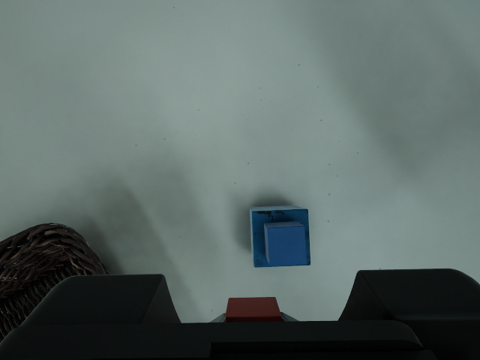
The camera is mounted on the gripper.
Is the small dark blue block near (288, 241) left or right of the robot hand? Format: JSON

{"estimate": "right"}

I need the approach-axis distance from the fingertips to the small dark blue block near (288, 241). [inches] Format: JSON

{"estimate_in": 2.6}

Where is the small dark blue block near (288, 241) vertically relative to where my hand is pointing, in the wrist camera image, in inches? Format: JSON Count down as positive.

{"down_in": -0.2}

